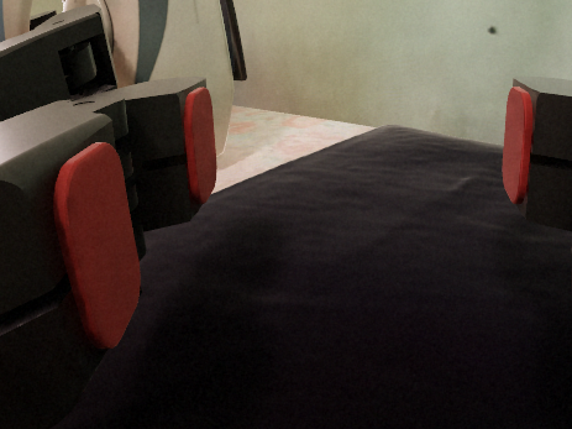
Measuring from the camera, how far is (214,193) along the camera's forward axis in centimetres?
28.8

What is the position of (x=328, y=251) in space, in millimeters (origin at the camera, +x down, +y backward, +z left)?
(17, -217, -19)

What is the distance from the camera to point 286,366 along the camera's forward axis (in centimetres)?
15.6

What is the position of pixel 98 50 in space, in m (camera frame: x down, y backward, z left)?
(-0.073, -0.204, 0.088)

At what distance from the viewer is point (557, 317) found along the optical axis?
0.157 metres

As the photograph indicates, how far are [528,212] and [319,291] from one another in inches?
3.62

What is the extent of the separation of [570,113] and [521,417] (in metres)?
0.089

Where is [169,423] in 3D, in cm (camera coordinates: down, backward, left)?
(6.3, -13.7, 3.7)

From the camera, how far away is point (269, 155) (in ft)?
1.136

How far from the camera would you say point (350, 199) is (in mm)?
263

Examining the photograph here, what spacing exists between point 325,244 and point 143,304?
0.086 meters

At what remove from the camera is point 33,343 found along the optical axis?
0.217 ft

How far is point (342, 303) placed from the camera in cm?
18.4

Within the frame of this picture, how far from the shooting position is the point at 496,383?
137mm

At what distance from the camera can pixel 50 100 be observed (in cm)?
17.5
